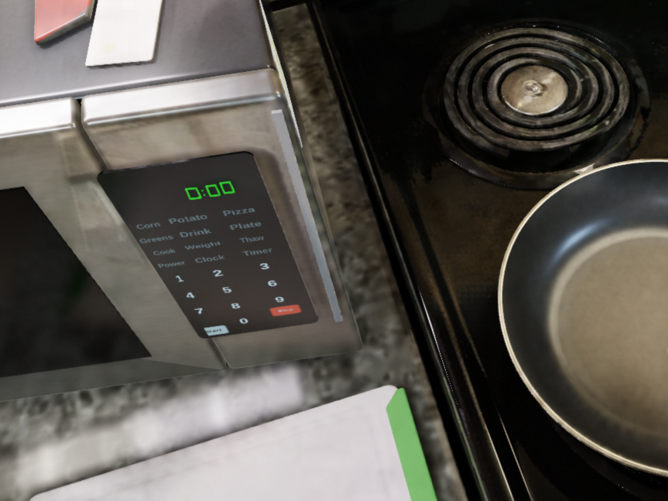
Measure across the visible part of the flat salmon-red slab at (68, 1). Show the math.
Physical span: about 3.4 cm
Endpoints: (35, 0), (94, 2)
Apparent span = sqrt((94 - 35)^2 + (2 - 0)^2) = 59 px
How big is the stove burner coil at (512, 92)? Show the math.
Physical span: about 14.8 cm
Endpoints: (445, 106), (623, 71)
Apparent span = sqrt((623 - 445)^2 + (106 - 71)^2) = 181 px
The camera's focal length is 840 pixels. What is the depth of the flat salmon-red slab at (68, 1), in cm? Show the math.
Distance from the camera = focal length * physical span / apparent span = 840 * 3.4 / 59 = 48.4 cm
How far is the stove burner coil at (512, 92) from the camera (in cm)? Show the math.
Distance from the camera = focal length * physical span / apparent span = 840 * 14.8 / 181 = 68.7 cm
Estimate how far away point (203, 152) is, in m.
0.43
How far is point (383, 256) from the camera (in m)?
0.68
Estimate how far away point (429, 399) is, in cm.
59.9
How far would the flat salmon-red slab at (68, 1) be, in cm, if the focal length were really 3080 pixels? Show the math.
Distance from the camera = focal length * physical span / apparent span = 3080 * 3.4 / 59 = 177.5 cm
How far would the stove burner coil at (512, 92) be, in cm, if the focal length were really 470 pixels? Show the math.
Distance from the camera = focal length * physical span / apparent span = 470 * 14.8 / 181 = 38.4 cm
